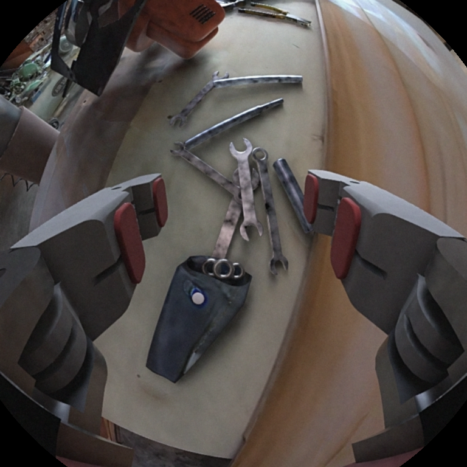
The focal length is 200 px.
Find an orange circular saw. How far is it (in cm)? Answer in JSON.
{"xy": [181, 32], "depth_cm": 17.0}
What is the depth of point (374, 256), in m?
0.05
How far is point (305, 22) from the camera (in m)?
0.25
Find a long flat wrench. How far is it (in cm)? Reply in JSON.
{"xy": [233, 213], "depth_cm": 22.0}
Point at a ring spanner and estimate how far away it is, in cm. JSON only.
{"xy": [267, 193], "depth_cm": 21.8}
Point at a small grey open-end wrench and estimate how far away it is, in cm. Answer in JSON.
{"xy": [218, 177], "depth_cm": 22.0}
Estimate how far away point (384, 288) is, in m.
0.05
